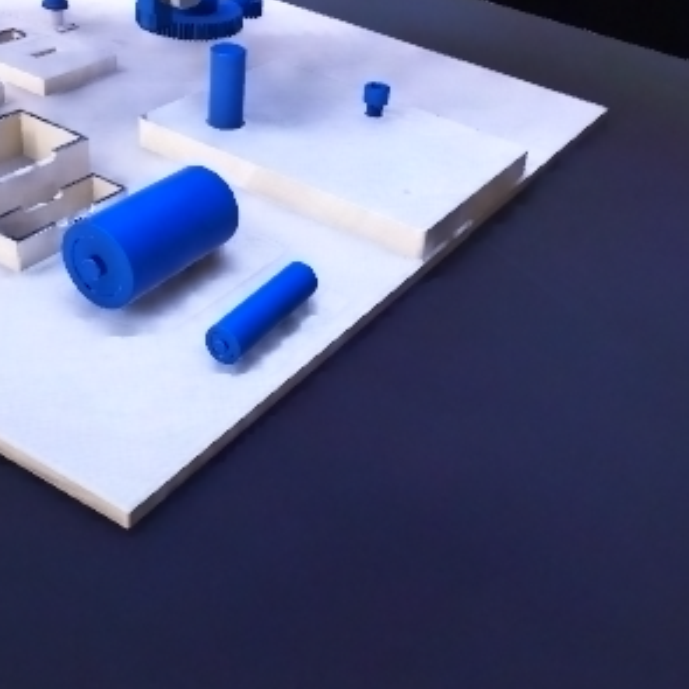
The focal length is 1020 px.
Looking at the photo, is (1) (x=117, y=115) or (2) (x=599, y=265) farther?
(1) (x=117, y=115)

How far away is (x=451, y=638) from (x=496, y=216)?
231mm

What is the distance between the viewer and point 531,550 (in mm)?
301

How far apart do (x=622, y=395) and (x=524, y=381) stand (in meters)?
0.036

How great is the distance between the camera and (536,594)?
0.946 ft

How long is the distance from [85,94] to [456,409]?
0.271 metres

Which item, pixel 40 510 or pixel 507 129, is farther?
pixel 507 129

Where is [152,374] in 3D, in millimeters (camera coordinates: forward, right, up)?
(340, -61, -9)

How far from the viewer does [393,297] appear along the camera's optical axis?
1.295ft

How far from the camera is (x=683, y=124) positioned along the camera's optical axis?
56.8 centimetres

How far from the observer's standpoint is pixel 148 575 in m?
0.284

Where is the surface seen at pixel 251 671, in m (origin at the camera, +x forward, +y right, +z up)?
(0.264, -0.022, -0.078)

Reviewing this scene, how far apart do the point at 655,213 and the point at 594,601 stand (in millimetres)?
243

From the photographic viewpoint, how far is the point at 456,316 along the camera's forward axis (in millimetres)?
392

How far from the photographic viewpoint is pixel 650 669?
27.2 cm

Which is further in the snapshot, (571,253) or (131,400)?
(571,253)

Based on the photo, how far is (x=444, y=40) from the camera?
64.0cm
